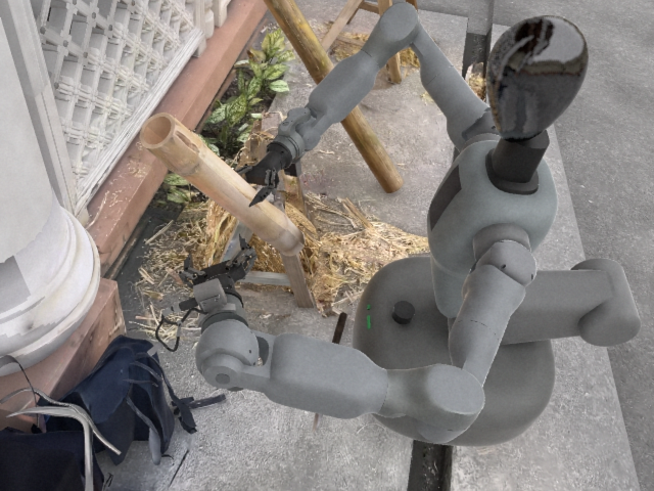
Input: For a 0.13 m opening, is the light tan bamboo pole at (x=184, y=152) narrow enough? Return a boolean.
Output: True
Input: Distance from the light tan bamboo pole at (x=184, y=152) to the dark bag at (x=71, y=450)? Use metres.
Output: My estimate is 0.71 m.
